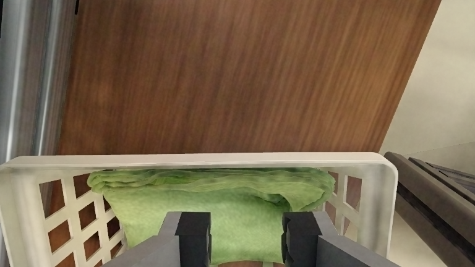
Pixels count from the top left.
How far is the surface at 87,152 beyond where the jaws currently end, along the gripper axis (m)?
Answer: Approx. 0.07 m
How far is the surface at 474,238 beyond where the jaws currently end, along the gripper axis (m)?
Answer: Approx. 0.07 m
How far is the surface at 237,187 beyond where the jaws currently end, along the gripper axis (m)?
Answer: Approx. 0.06 m
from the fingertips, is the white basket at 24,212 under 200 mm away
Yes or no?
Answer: Yes
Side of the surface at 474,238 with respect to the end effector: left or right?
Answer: Right
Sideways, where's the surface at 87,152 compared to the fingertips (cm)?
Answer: Left 9 cm
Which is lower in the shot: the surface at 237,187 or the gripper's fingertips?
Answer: The gripper's fingertips
